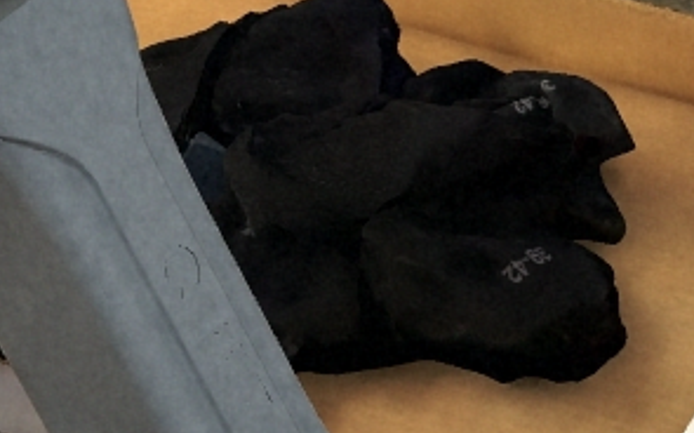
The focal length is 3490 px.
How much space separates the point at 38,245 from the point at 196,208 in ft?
0.146

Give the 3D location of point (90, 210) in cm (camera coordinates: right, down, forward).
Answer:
(-6.3, -0.1, 85.7)

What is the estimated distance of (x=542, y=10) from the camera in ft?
4.914

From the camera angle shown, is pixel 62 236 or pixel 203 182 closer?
pixel 62 236

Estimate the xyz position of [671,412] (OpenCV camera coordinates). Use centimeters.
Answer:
(12.3, 7.4, 131.8)

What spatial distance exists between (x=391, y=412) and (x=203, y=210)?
1.471 ft

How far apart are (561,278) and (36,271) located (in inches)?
19.85

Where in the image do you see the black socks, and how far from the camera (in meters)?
(459,144), 1.370 meters

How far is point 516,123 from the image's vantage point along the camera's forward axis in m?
1.381

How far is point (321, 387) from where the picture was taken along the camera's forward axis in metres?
1.336

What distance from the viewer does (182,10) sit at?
1.543m

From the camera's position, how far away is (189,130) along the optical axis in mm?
1439

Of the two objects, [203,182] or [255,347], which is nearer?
[255,347]

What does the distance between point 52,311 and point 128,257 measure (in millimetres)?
25

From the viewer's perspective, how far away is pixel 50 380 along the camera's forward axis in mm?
886

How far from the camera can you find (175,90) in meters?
1.438

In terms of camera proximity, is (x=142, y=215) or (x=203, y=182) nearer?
(x=142, y=215)

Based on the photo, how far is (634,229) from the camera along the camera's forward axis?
1.408 metres
